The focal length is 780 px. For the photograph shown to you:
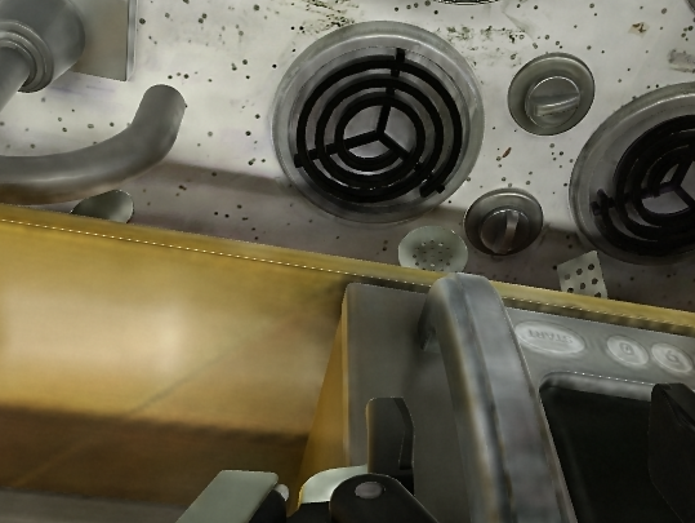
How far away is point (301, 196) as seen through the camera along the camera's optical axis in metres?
0.53

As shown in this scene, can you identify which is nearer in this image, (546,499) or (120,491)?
(546,499)

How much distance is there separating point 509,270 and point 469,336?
14.81 inches

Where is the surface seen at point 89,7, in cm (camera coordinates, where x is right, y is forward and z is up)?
(-14.2, 43.7, 14.0)

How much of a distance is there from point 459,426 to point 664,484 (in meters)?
0.05

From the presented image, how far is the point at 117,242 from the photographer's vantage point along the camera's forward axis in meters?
0.25

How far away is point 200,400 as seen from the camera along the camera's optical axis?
0.30 meters

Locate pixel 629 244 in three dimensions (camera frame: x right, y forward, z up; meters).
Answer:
(0.195, 0.531, 0.012)

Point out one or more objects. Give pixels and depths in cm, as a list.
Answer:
- hanging perforated utensil (587, 275): 47.1 cm
- hob knob (547, 103): 46.9 cm
- tap spout (43, 171): 29.8 cm

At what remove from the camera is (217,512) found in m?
0.11

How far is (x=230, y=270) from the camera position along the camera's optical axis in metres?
0.26

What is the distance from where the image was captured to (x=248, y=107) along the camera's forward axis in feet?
1.61

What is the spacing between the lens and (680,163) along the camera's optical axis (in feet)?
1.66

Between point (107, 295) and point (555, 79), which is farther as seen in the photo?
point (555, 79)

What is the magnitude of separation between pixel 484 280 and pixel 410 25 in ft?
0.92

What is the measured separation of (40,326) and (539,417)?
0.589ft

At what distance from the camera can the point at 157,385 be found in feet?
0.95

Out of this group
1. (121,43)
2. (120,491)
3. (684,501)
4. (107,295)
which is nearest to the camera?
(684,501)
